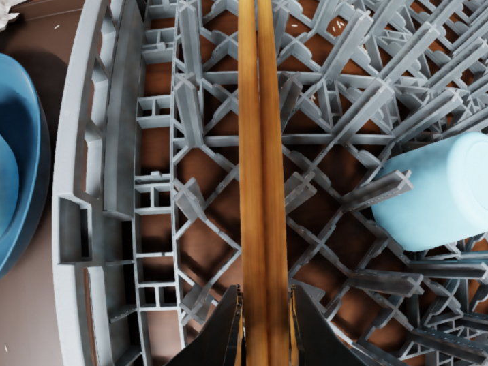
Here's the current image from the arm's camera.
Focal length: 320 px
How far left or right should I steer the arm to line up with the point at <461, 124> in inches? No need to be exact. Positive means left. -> -6
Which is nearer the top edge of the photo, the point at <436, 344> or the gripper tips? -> the gripper tips
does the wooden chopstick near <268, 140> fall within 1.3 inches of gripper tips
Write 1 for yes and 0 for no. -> 0
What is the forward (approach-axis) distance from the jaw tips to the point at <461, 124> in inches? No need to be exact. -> 6
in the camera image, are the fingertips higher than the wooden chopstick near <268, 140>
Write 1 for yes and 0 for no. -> 0
